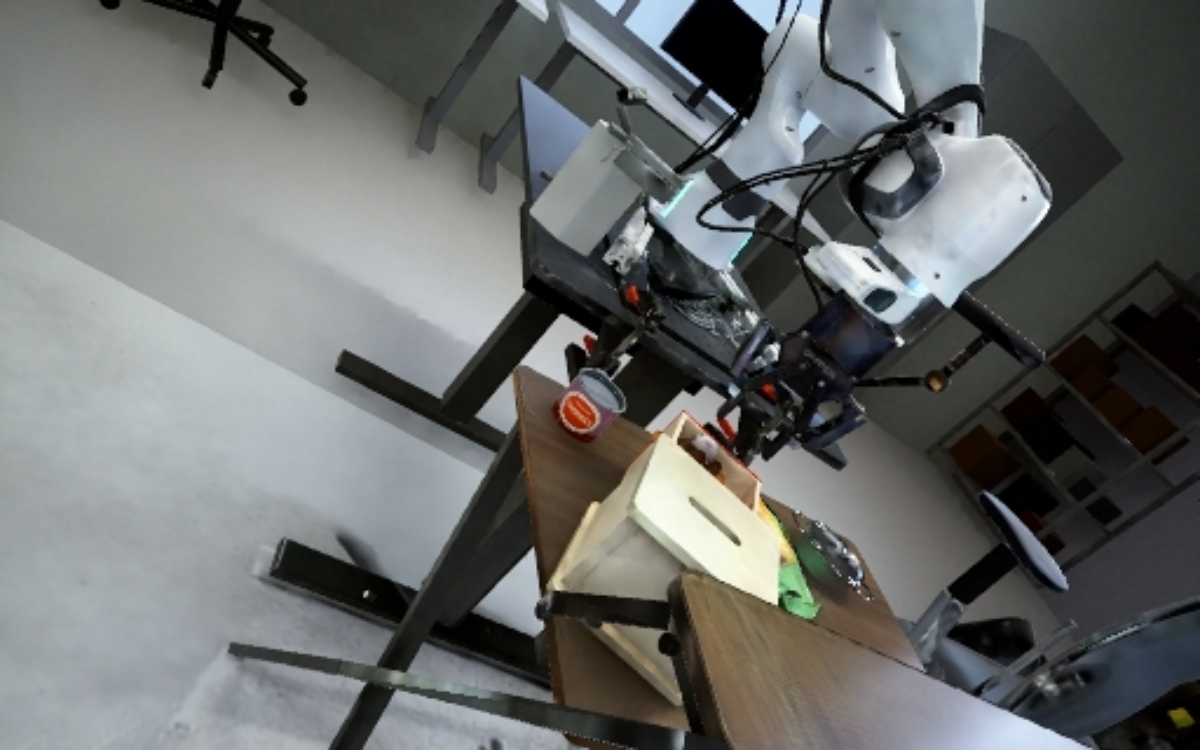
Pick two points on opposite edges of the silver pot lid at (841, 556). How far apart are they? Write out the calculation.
Physical size ≈ 9.8 cm
Edge pixels: (808, 523), (864, 579)
Size in the image = sqrt((864 - 808)^2 + (579 - 523)^2) = 79 px
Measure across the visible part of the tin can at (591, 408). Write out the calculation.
Physical size ≈ 6.0 cm
Edge pixels: (569, 386), (609, 426)
Size in the image = sqrt((609 - 569)^2 + (426 - 386)^2) = 57 px
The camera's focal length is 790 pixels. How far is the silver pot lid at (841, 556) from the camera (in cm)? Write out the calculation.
Depth = focal length * physical size / size in the image = 790 * 9.8 / 79 = 98.0 cm
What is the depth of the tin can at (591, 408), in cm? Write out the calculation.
Depth = focal length * physical size / size in the image = 790 * 6.0 / 57 = 83.2 cm
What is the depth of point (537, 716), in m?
0.52
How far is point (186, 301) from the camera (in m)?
1.73
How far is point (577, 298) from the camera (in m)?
1.01
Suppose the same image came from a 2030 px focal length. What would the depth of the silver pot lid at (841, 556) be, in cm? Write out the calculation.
Depth = focal length * physical size / size in the image = 2030 * 9.8 / 79 = 251.8 cm
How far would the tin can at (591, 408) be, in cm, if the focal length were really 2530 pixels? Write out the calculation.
Depth = focal length * physical size / size in the image = 2530 * 6.0 / 57 = 266.3 cm
